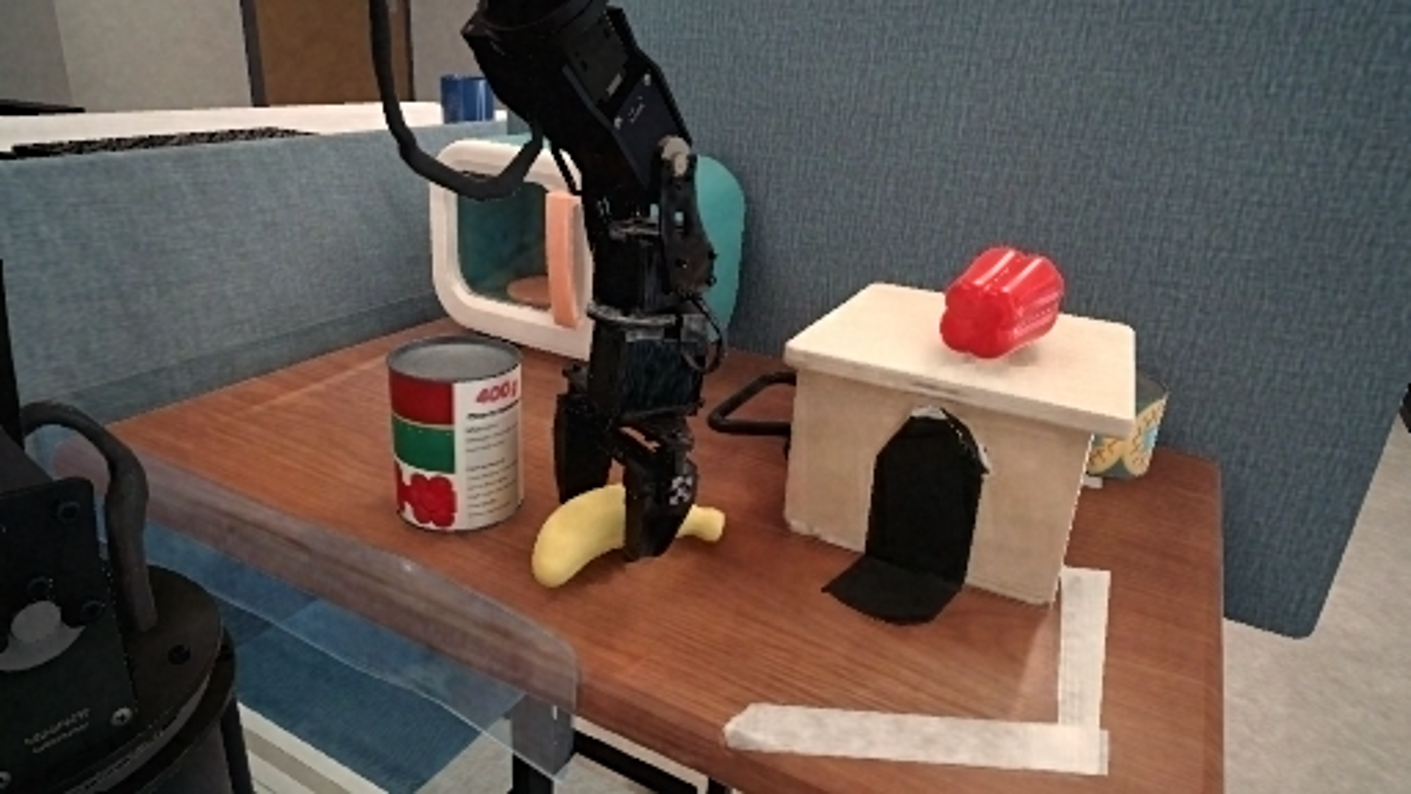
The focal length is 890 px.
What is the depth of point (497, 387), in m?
0.42
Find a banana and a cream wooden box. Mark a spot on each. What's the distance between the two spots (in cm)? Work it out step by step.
Banana: pixel (591, 533), depth ~ 40.1 cm
Cream wooden box: pixel (921, 481), depth ~ 41.2 cm
Gap in the image plane ~ 15.4 cm
Depth gap = 41.2 - 40.1 = 1.1 cm
Distance = sqrt(gap in the image plane**2 + depth gap**2) = sqrt(15.4**2 + 1.1**2) = 15.4 cm
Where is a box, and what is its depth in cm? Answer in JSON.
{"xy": [717, 420], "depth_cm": 47.4}
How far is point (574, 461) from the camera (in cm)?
42.5
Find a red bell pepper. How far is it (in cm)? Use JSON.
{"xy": [996, 282], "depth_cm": 39.9}
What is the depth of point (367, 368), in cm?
63.0
